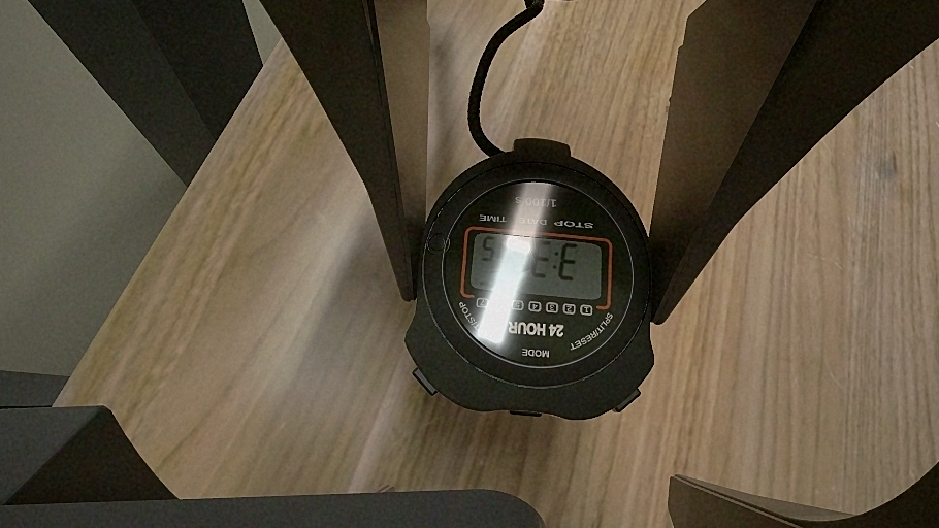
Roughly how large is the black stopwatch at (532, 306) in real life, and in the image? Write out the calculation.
Physical size ~ 7.0 cm
Opposite edges: (523, 415), (548, 139)
Size in the image = sqrt((548 - 523)**2 + (415 - 139)**2) = 277 px
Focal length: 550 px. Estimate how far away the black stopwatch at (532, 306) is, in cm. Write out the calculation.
Distance = focal length * physical size / size in the image = 550 * 7.0 / 277 = 13.9 cm
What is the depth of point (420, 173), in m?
0.133
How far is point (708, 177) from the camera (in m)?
0.108
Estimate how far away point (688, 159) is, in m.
0.121
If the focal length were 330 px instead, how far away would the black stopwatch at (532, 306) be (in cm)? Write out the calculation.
Distance = focal length * physical size / size in the image = 330 * 7.0 / 277 = 8.3 cm
